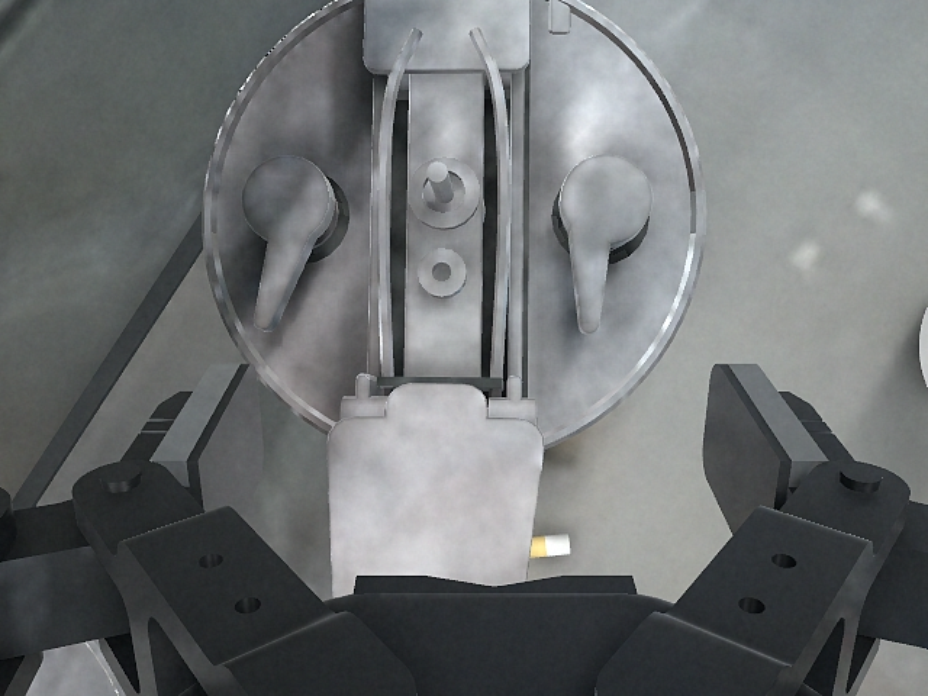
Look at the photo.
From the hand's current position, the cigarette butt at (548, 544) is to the right.
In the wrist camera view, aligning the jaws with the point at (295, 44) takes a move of 43 mm to the left and 56 mm up.
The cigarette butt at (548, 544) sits 333 mm from the camera.
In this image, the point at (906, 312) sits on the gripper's right.
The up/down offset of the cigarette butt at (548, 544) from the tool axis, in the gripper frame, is 116 mm down.
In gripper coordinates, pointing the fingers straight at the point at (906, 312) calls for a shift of 155 mm to the right and 43 mm down.
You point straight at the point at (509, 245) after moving 6 mm to the right and 17 mm up.
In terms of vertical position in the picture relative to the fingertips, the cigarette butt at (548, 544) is further down.
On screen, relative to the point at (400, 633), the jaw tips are higher.
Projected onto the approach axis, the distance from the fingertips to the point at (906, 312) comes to 165 mm.
